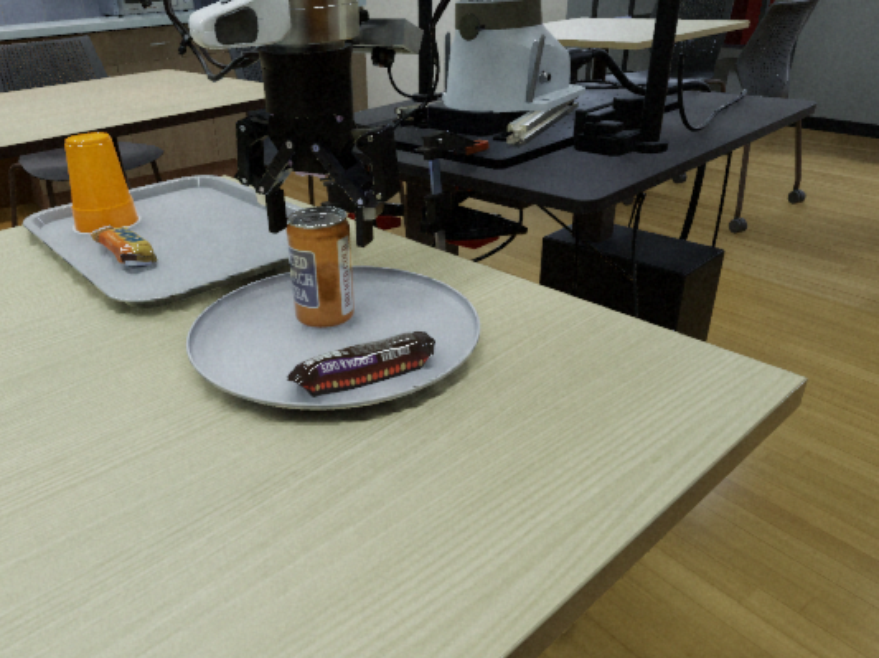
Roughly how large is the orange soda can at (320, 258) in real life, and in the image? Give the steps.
Real size ≈ 11.5 cm
Edge pixels: (315, 206), (327, 329)
Size in the image = √((327 - 315)² + (329 - 206)²) = 124 px
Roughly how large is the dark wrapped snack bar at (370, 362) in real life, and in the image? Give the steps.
Real size ≈ 12.3 cm
Edge pixels: (293, 382), (433, 347)
Size in the image = √((433 - 293)² + (382 - 347)²) = 144 px
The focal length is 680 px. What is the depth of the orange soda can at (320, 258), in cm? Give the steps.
Depth = focal length × real size / size in the image = 680 × 11.5 / 124 = 63.1 cm
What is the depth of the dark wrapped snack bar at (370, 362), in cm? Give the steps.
Depth = focal length × real size / size in the image = 680 × 12.3 / 144 = 58.1 cm
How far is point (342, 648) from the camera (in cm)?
34.7
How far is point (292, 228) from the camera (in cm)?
60.4
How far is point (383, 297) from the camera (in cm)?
70.3
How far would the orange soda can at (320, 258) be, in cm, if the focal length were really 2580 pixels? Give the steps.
Depth = focal length × real size / size in the image = 2580 × 11.5 / 124 = 239.3 cm
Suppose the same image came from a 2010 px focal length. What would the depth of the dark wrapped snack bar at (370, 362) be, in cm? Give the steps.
Depth = focal length × real size / size in the image = 2010 × 12.3 / 144 = 171.7 cm
